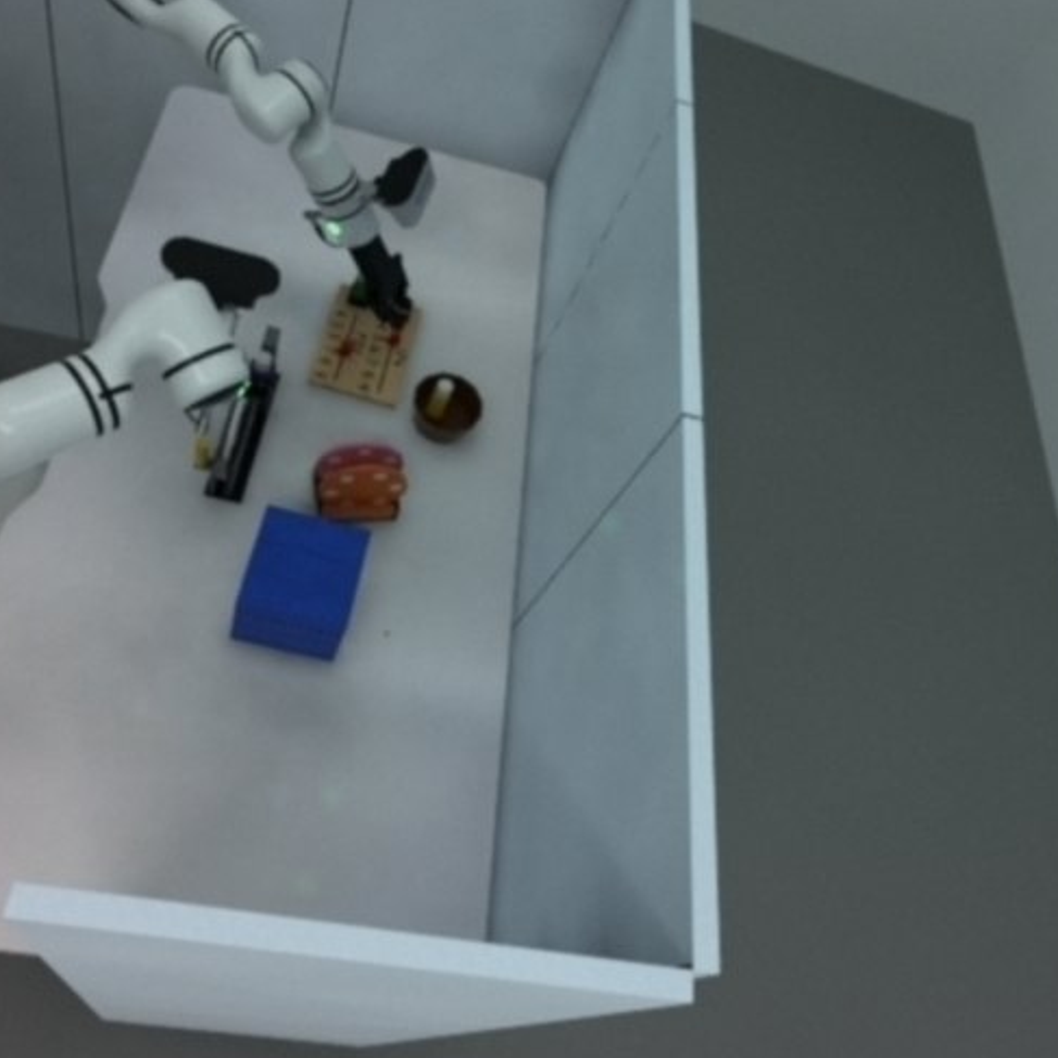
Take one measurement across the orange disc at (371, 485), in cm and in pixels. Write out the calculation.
Actual span ≈ 10.3 cm
Edge pixels: (319, 485), (407, 485)
Apparent span = 407 − 319 = 88 px
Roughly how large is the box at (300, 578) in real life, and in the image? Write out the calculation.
Actual span ≈ 15.7 cm
Edge pixels: (282, 651), (316, 517)
Apparent span = √((316 − 282)² + (651 − 517)²) = 138 px
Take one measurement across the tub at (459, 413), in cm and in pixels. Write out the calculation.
Actual span ≈ 9.3 cm
Edge pixels: (418, 384), (469, 430)
Apparent span = √((469 − 418)² + (430 − 384)²) = 69 px
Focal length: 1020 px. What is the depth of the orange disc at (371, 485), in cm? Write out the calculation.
Depth = focal length × actual span / apparent span = 1020 × 10.3 / 88 = 119.4 cm
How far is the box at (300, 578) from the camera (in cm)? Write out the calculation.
Depth = focal length × actual span / apparent span = 1020 × 15.7 / 138 = 116.0 cm
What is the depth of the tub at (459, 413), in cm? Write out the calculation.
Depth = focal length × actual span / apparent span = 1020 × 9.3 / 69 = 137.5 cm
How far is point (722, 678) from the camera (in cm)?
216.6
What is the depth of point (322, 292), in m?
1.409
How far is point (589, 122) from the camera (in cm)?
146.1
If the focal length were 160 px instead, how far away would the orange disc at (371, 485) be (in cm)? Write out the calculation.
Depth = focal length × actual span / apparent span = 160 × 10.3 / 88 = 18.7 cm
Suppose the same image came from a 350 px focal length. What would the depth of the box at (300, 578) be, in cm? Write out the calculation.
Depth = focal length × actual span / apparent span = 350 × 15.7 / 138 = 39.8 cm
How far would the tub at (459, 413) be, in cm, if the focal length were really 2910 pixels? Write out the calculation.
Depth = focal length × actual span / apparent span = 2910 × 9.3 / 69 = 392.2 cm
